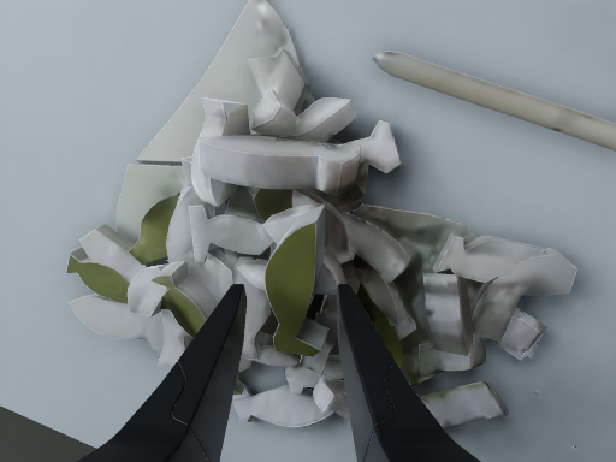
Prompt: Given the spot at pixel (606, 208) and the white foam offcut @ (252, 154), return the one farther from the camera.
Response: spot at pixel (606, 208)

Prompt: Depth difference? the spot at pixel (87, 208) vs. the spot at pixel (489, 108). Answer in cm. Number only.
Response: 4.8

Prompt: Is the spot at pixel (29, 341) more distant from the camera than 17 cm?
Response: Yes

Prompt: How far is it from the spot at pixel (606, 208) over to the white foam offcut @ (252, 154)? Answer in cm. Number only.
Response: 14.8

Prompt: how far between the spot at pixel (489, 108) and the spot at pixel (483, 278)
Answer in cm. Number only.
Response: 7.0

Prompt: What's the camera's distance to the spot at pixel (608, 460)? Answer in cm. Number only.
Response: 18.2

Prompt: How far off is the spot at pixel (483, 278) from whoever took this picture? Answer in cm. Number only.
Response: 15.7

